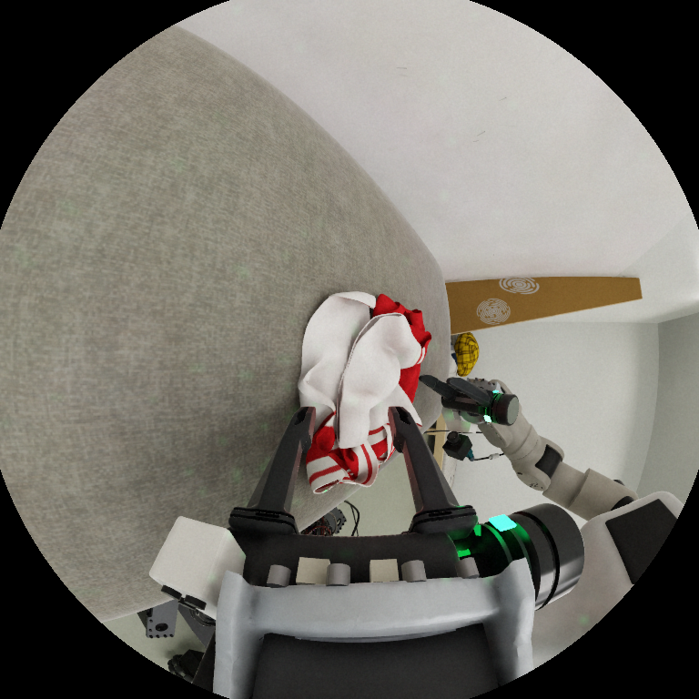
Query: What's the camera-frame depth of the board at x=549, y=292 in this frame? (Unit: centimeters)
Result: The camera is 87.6 cm from the board at x=549, y=292.
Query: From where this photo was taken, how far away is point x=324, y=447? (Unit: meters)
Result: About 0.164 m.
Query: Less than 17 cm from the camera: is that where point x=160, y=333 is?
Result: Yes
